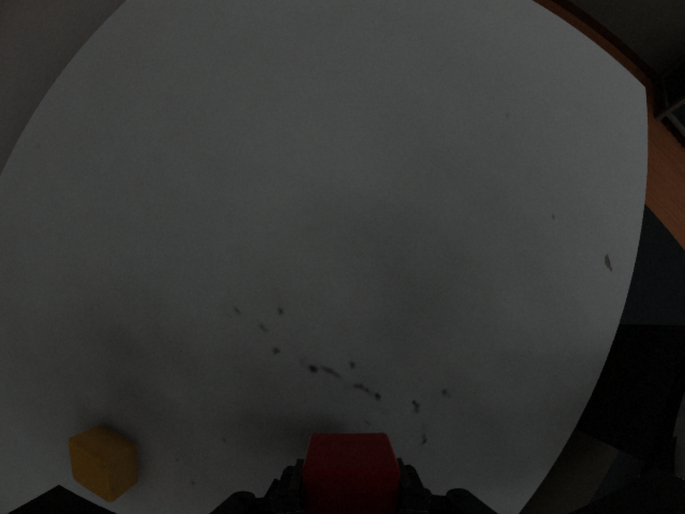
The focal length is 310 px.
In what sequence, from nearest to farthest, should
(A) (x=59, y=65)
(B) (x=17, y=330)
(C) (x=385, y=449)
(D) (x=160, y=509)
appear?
(C) (x=385, y=449) < (D) (x=160, y=509) < (B) (x=17, y=330) < (A) (x=59, y=65)

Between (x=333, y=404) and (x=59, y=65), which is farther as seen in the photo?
(x=59, y=65)

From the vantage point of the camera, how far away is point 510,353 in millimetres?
212

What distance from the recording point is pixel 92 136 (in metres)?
0.246

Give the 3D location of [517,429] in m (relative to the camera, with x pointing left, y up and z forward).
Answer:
(-0.144, -0.143, 0.202)

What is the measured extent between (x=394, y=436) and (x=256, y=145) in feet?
0.829

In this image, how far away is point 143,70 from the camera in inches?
10.10

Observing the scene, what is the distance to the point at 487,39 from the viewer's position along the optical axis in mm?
257

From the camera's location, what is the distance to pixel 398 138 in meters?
0.237

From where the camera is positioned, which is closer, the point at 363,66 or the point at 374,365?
the point at 374,365

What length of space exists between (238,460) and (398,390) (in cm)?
14.0

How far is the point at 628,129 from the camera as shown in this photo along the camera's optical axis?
0.797 feet

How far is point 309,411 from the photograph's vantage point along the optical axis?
0.208 meters

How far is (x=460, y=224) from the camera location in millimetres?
227

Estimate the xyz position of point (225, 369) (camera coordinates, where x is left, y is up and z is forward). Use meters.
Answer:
(0.088, -0.085, 0.213)

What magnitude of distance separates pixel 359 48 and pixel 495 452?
14.91 inches

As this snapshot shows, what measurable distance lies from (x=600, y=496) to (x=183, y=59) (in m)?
2.071
